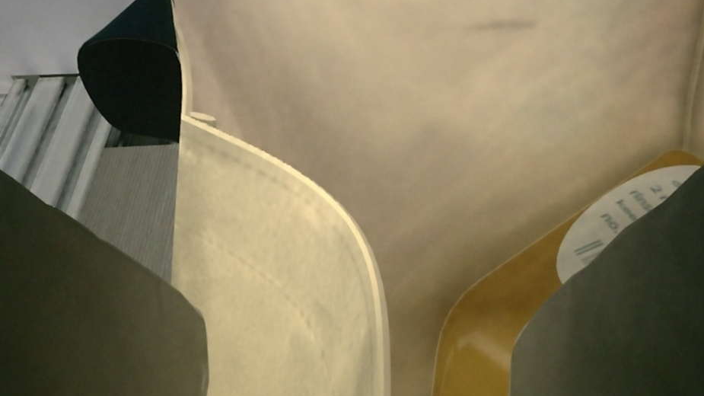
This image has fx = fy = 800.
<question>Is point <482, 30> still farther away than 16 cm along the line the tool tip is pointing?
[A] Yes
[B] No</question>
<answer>[A] Yes</answer>
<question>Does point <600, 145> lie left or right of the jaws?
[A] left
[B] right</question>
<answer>[B] right</answer>
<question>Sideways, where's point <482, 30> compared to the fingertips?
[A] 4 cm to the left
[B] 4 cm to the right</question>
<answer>[B] 4 cm to the right</answer>
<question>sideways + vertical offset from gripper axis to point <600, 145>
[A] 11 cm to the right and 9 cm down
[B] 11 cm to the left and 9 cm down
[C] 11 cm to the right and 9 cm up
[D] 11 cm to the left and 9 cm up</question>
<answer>[A] 11 cm to the right and 9 cm down</answer>
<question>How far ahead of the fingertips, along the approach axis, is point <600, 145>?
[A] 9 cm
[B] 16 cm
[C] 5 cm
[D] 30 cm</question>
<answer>[D] 30 cm</answer>
